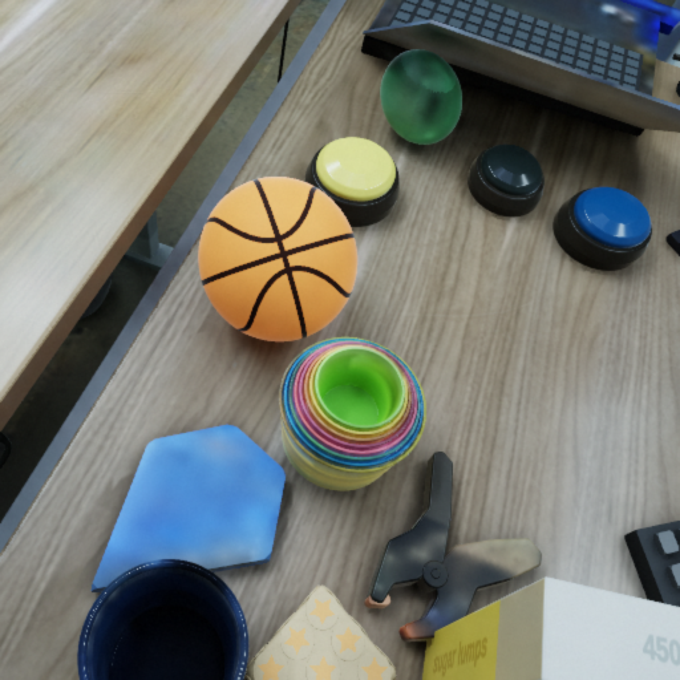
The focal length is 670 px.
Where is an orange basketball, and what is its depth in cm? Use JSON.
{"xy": [306, 262], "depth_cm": 42.0}
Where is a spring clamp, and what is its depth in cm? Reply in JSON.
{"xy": [514, 559], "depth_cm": 43.0}
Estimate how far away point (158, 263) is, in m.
1.455
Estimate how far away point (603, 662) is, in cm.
26.2
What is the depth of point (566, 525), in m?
0.467
